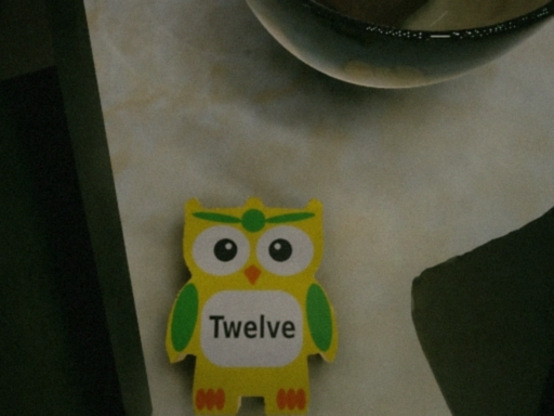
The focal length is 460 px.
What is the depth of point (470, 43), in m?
0.121
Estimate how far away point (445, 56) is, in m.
0.127
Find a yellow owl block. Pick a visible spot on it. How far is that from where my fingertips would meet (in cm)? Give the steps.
Where the fingertips would meet: pixel (258, 271), depth: about 12.3 cm
Yellow owl block: pixel (266, 332), depth: about 14.8 cm
Forward = object depth - fingertip depth = 14.8 - 12.3 = 2.5 cm
Right of the fingertips: about 0.2 cm
Down from the fingertips: about 2.3 cm
Total distance = sqrt(forward^2 + right^2 + down^2) = sqrt(2.5^2 + 0.2^2 + 2.3^2) = 3.4 cm
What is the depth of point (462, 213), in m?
0.178
